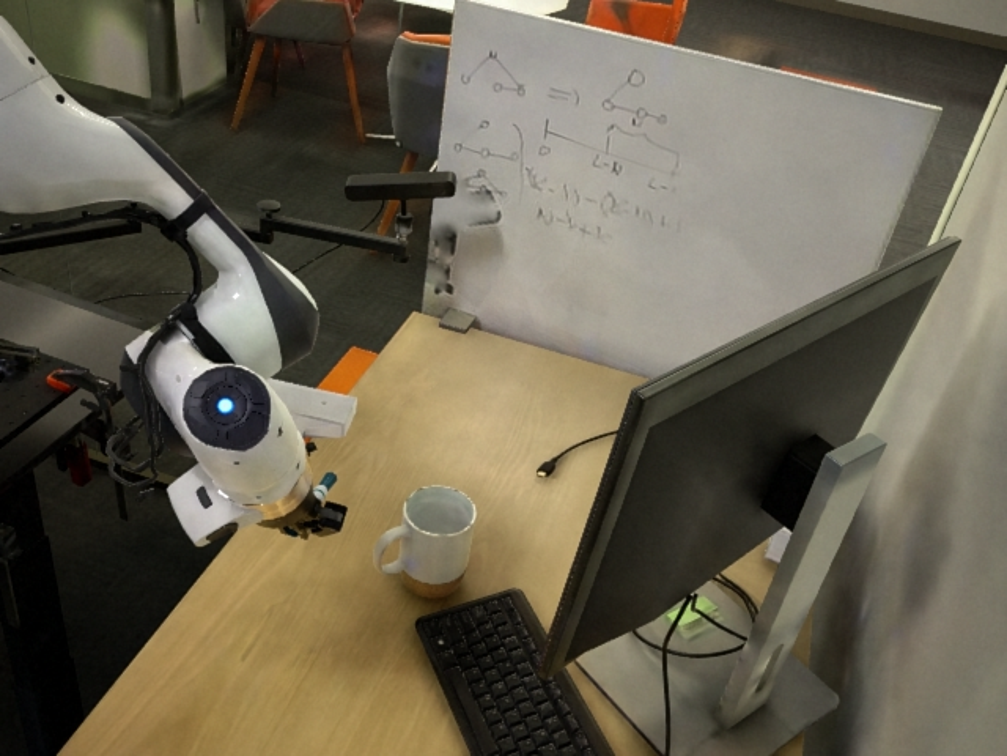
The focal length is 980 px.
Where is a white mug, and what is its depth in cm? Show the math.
Location: (427, 536)
Edge pixels: (405, 585), (459, 491)
Span in pixels = sqrt((459 - 405)**2 + (585 - 491)**2) = 108 px
Real span ~ 13.5 cm
Distance from the camera = focal length * real span / span in pixels = 980 * 13.5 / 108 = 122.5 cm
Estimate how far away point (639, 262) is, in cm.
160.7
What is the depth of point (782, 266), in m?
1.54
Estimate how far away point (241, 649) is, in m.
1.11
